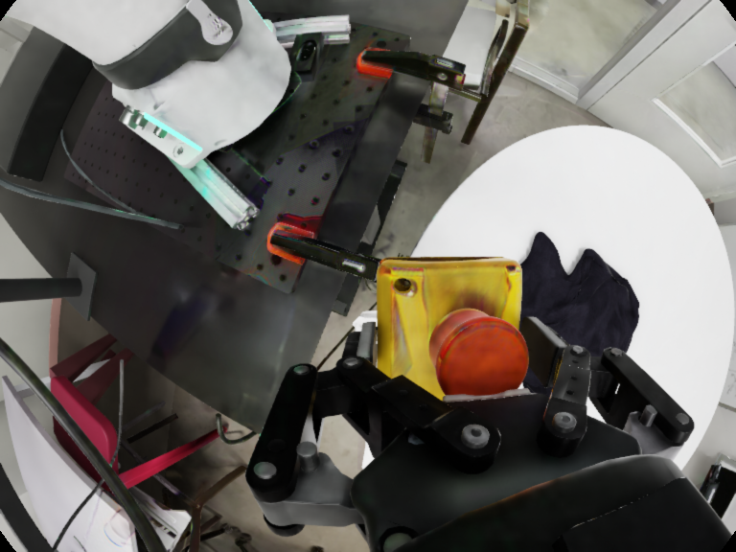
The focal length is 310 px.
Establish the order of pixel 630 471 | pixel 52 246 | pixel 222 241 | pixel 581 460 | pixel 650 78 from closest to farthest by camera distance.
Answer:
pixel 630 471
pixel 581 460
pixel 222 241
pixel 52 246
pixel 650 78

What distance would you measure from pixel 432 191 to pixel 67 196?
109.1cm

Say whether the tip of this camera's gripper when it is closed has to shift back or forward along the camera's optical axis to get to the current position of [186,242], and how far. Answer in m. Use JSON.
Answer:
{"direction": "forward", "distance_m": 0.117}

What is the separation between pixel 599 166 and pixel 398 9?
39.6 cm

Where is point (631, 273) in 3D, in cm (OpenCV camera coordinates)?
(44.4, -0.4, 38.7)

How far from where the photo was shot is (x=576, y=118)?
106.0 centimetres

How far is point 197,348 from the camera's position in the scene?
0.967 ft

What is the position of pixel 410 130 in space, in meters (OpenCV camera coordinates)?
(0.167, -0.570, 1.112)

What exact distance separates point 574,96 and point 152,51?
62.42 inches

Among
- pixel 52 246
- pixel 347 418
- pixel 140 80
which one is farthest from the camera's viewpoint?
pixel 52 246

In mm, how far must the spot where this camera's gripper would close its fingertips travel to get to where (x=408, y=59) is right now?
240

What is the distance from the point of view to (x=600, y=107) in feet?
3.22

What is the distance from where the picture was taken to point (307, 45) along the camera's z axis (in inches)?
9.88

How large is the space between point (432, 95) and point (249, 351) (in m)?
0.33

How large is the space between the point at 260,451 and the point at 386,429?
0.04 meters

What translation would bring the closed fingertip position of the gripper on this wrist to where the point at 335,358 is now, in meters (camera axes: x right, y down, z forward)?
(-0.165, 0.284, 0.969)

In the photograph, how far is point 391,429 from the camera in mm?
91

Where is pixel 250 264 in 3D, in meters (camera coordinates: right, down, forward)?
(-0.111, -0.010, 0.276)

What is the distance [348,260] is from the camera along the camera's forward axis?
0.23 metres

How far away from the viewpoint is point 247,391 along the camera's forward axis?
0.29 meters

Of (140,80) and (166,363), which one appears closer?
(140,80)

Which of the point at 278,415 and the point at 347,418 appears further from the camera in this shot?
the point at 347,418

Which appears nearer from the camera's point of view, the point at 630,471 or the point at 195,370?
the point at 630,471

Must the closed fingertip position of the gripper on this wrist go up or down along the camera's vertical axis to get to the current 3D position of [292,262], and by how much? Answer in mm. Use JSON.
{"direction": "up", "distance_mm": 42}

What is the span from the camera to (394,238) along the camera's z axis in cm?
111.8

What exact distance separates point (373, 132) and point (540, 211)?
0.28m

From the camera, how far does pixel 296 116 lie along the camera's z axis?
272 mm
